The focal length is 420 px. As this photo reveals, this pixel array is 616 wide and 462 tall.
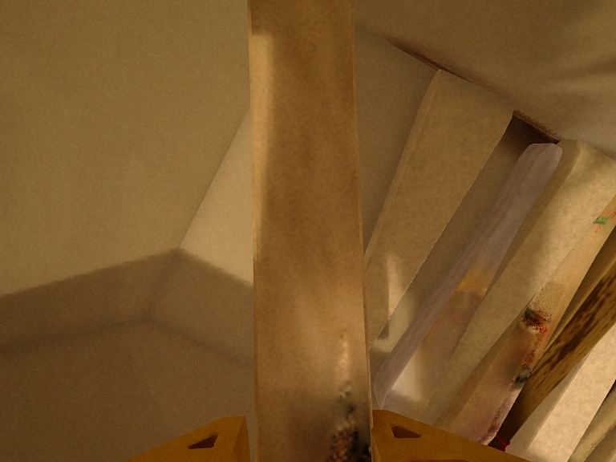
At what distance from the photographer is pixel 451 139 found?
0.203 m

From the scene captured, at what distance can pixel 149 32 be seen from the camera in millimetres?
154

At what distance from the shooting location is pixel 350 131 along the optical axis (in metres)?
0.074

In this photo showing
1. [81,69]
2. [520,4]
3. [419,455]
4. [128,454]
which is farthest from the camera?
[128,454]

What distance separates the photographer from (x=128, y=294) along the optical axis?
0.223 metres

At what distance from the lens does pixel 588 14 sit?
0.104 metres

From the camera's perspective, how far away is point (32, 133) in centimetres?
13.9

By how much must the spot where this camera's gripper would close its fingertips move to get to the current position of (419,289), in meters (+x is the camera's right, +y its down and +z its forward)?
(0.064, -0.008, 0.153)

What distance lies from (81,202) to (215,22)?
0.300 feet

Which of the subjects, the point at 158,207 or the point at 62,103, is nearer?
the point at 62,103

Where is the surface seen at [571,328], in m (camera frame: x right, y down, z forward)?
(0.143, 0.053, 0.230)

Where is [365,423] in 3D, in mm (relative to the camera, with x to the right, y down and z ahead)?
(11, 35, 78)

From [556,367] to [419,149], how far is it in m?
0.148

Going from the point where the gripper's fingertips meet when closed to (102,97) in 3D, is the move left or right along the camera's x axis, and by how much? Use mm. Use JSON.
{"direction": "left", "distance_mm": 73}

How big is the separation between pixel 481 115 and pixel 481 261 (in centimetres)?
7.3

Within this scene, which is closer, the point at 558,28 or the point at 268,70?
the point at 268,70

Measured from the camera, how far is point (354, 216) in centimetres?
7.6

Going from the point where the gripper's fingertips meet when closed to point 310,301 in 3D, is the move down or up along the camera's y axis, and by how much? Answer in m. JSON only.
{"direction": "up", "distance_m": 0.029}

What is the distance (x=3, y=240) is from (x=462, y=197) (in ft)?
0.642

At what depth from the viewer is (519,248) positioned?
0.708ft

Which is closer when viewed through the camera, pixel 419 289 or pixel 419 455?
pixel 419 455

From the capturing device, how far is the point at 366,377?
7.7 cm

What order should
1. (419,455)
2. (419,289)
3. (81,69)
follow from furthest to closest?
(419,289) → (81,69) → (419,455)

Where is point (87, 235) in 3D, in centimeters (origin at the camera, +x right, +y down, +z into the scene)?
(-9.3, 0.2, 18.0)

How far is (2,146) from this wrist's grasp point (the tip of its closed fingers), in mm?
126

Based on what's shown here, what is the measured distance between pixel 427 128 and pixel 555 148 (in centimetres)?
6.6
